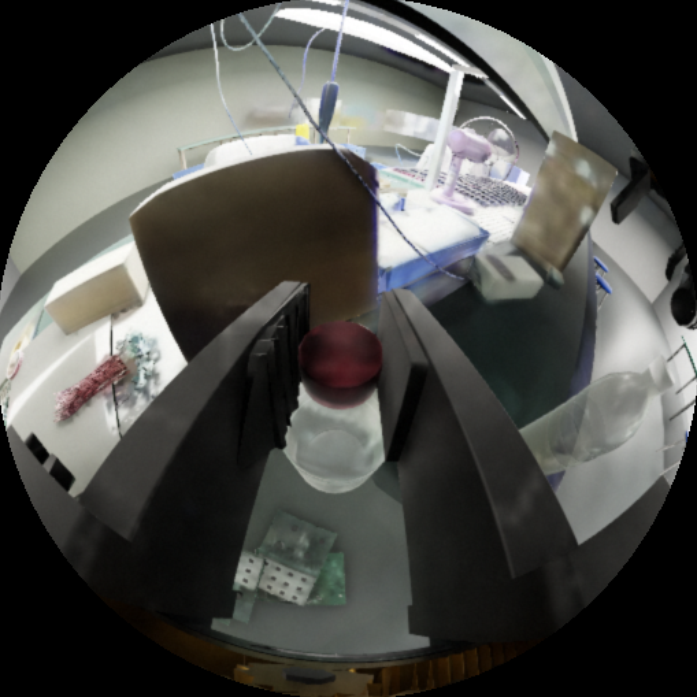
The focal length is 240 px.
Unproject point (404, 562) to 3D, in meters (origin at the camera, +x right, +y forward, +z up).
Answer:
(0.053, 0.163, -0.203)

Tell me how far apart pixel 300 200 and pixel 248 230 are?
0.182ft

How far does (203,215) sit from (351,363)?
0.189 m

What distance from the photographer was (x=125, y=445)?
0.017 m

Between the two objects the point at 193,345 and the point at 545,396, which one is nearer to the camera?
the point at 193,345

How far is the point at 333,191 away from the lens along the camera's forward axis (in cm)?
20.2

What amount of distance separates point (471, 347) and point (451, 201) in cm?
57.4

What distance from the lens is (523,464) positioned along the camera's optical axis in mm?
19

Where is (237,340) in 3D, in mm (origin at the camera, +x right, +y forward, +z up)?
(-19, 39, 1)

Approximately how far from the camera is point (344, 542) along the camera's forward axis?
6.82 inches

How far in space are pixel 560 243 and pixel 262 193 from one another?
75.8 centimetres

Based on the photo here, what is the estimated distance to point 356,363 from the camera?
66 millimetres

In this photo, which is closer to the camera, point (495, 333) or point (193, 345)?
point (193, 345)

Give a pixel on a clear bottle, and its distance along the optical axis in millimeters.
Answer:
(563, 429), 138 millimeters

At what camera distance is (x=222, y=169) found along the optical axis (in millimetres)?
141

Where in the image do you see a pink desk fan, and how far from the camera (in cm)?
(460,148), 47.7 cm

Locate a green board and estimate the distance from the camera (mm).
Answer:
(334, 581), 143 mm

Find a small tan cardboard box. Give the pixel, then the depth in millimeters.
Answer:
(119,280), 244 millimeters

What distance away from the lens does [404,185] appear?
30.81 inches

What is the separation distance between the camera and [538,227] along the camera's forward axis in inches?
19.33

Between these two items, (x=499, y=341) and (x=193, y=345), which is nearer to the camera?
(x=193, y=345)
